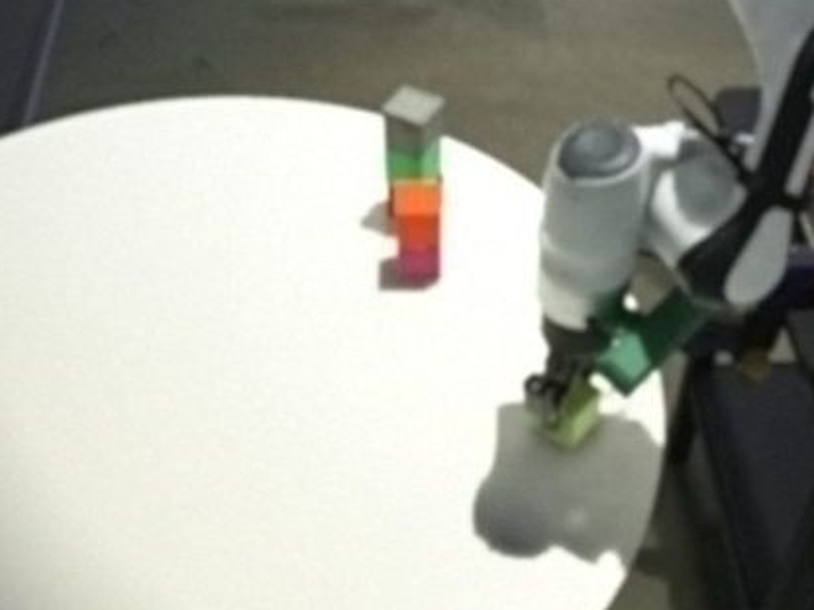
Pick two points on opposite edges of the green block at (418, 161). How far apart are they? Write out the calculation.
Real size ≈ 7.2 cm
Opposite edges: (382, 165), (443, 159)
Apparent size = √((443 − 382)² + (165 − 159)²) = 61 px
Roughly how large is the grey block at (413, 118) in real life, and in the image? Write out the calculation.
Real size ≈ 7.2 cm
Opposite edges: (402, 152), (423, 92)
Apparent size = √((423 − 402)² + (152 − 92)²) = 64 px
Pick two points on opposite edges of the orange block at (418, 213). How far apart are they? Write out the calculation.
Real size ≈ 7.1 cm
Opposite edges: (418, 182), (418, 246)
Apparent size = 246 − 182 = 64 px
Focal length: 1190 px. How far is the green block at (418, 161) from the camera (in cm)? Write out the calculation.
Distance from the camera = focal length × real size ÷ apparent size = 1190 × 7.2 ÷ 61 = 140.5 cm
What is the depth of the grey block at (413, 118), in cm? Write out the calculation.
Distance from the camera = focal length × real size ÷ apparent size = 1190 × 7.2 ÷ 64 = 133.9 cm
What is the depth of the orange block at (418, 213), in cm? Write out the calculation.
Distance from the camera = focal length × real size ÷ apparent size = 1190 × 7.1 ÷ 64 = 132.0 cm
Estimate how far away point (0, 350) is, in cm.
127.8
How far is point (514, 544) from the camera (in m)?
1.157
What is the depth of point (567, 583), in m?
1.131
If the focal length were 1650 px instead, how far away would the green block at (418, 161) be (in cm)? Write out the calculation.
Distance from the camera = focal length × real size ÷ apparent size = 1650 × 7.2 ÷ 61 = 194.8 cm
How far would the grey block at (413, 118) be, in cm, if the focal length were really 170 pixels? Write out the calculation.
Distance from the camera = focal length × real size ÷ apparent size = 170 × 7.2 ÷ 64 = 19.1 cm
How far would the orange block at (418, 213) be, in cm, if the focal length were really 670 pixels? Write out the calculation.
Distance from the camera = focal length × real size ÷ apparent size = 670 × 7.1 ÷ 64 = 74.3 cm
